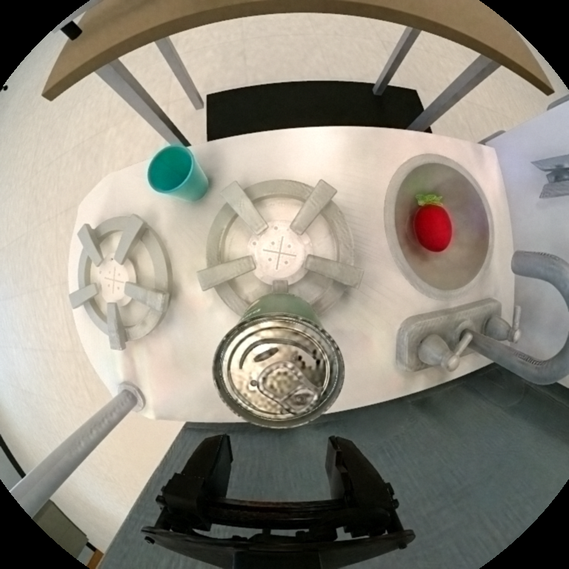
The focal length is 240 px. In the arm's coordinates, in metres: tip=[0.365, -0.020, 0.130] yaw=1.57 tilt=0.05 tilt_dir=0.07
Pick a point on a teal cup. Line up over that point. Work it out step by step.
Teal cup: pixel (179, 183)
Spot straight below the gripper: (281, 365)
Error right in the image: about -0.096 m
Error up in the image: about 0.175 m
Image right, in the arm's axes = (cos(yaw), sin(yaw)) = (cos(1.57), sin(1.57)) = (0.001, 1.000)
Image up, in the arm's axes = (-sin(yaw), cos(yaw)) = (-1.000, 0.001)
Move = error right * image right + error up * image up = -0.096 * (0.001, 1.000) + 0.175 * (-1.000, 0.001) = (-0.175, -0.096) m
Goal = tip + move = (0.365, -0.020) + (-0.175, -0.096) = (0.190, -0.116) m
Distance to move = sqrt((-0.175)^2 + (-0.096)^2) = 0.200 m
Lined up already (within 0.02 m)? 0.200 >= 0.02, so no
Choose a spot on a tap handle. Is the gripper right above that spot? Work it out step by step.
Tap handle: pixel (441, 352)
Spot straight below the gripper: (281, 365)
Error right in the image: about 0.143 m
Error up in the image: about 0.022 m
Image right, in the arm's axes = (cos(yaw), sin(yaw)) = (cos(1.57), sin(1.57)) = (0.001, 1.000)
Image up, in the arm's axes = (-sin(yaw), cos(yaw)) = (-1.000, 0.001)
Move = error right * image right + error up * image up = 0.143 * (0.001, 1.000) + 0.022 * (-1.000, 0.001) = (-0.022, 0.143) m
Goal = tip + move = (0.365, -0.020) + (-0.022, 0.143) = (0.343, 0.123) m
Distance to move = sqrt((-0.022)^2 + 0.143^2) = 0.145 m
Lined up (within 0.02 m)? 0.145 >= 0.02, so no
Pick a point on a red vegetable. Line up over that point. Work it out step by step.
Red vegetable: pixel (434, 234)
Spot straight below the gripper: (281, 365)
Error right in the image: about 0.168 m
Error up in the image: about 0.132 m
Image right, in the arm's axes = (cos(yaw), sin(yaw)) = (cos(1.57), sin(1.57)) = (0.001, 1.000)
Image up, in the arm's axes = (-sin(yaw), cos(yaw)) = (-1.000, 0.001)
Move = error right * image right + error up * image up = 0.168 * (0.001, 1.000) + 0.132 * (-1.000, 0.001) = (-0.132, 0.168) m
Goal = tip + move = (0.365, -0.020) + (-0.132, 0.168) = (0.233, 0.148) m
Distance to move = sqrt((-0.132)^2 + 0.168^2) = 0.214 m
Lined up already (within 0.02 m)? 0.214 >= 0.02, so no
